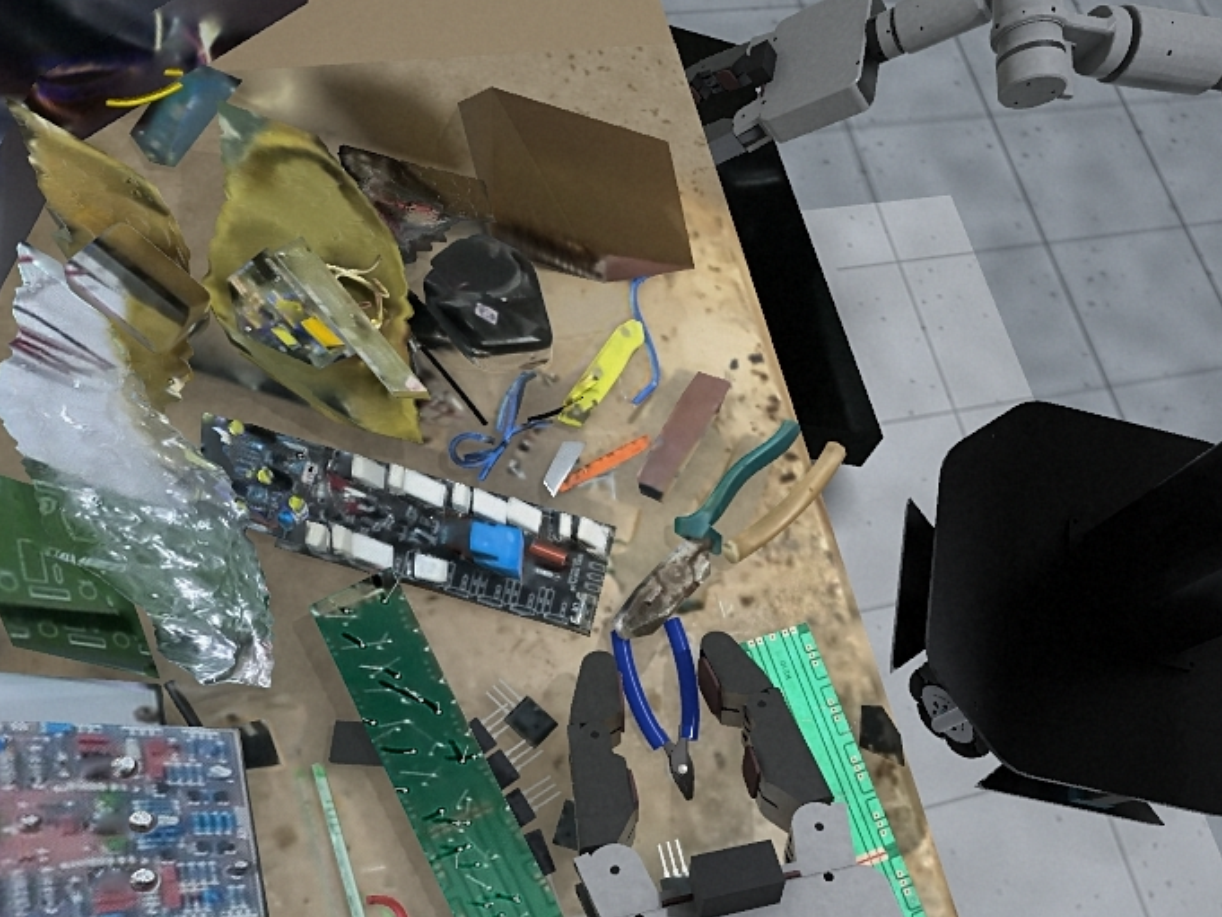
The distance between the lens and the black circuit board at pixel (340, 501) is 59.7 cm.
The crumpled olive sheet at pixel (286, 183) has a depth from the camera of 61.4 cm.
The estimated depth of the blue handled side cutters at pixel (677, 768) from the camera is 58.0 cm.
